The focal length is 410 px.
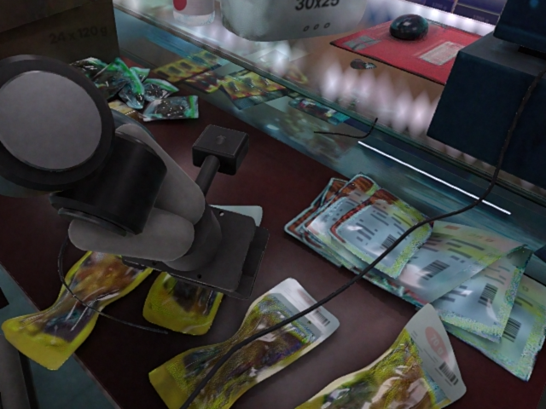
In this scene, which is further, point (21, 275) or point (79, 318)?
point (21, 275)

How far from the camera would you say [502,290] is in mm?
443

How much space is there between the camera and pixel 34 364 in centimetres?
113.0

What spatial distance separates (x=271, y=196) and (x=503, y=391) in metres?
0.334

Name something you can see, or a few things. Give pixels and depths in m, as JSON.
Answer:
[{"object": "yellow snack packet", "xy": [61, 325], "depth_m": 0.369}]

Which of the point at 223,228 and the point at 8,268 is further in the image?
the point at 8,268

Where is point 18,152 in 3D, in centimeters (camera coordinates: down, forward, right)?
(-2.2, 17.9, -11.0)

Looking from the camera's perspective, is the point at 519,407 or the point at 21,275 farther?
the point at 21,275

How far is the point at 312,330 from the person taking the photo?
1.295 feet

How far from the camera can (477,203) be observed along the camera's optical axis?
44.8cm

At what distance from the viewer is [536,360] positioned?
406mm

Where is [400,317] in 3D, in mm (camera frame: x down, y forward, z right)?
(118, 430, 133)

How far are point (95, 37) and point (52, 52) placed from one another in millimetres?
86

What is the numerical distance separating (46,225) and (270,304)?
0.282 meters

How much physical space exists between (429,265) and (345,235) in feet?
0.319

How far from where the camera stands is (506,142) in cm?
43.9

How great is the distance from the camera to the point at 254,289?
0.439m

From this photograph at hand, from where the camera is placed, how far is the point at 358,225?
48.7 centimetres
